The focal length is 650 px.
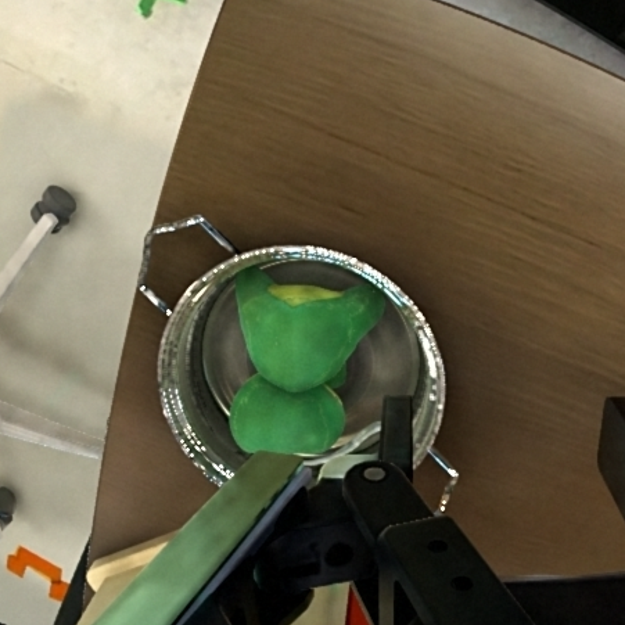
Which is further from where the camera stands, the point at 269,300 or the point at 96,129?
the point at 96,129

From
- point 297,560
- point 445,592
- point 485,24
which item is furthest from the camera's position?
point 485,24

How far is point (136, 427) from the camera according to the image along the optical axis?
266 mm

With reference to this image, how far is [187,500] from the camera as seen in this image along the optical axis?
0.27 metres

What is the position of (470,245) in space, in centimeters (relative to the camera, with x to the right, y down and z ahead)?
(5.6, -2.4, 22.5)

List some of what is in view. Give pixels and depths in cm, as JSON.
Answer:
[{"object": "green plush toy", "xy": [291, 348], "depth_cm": 20.8}]

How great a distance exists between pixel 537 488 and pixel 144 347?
0.17 metres

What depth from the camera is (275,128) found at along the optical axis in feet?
0.73

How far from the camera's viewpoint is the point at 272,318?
20.9 centimetres

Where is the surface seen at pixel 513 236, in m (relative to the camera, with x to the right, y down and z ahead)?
(0.071, -0.028, 0.222)

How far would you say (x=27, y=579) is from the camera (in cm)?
123.6

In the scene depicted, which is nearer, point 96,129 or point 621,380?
point 621,380

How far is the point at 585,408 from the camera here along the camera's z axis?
0.774ft

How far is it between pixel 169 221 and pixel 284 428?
0.09 meters

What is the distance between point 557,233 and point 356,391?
9.6cm

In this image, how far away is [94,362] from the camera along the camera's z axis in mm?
1059

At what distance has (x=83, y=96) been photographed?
938mm

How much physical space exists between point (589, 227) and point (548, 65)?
0.06 metres
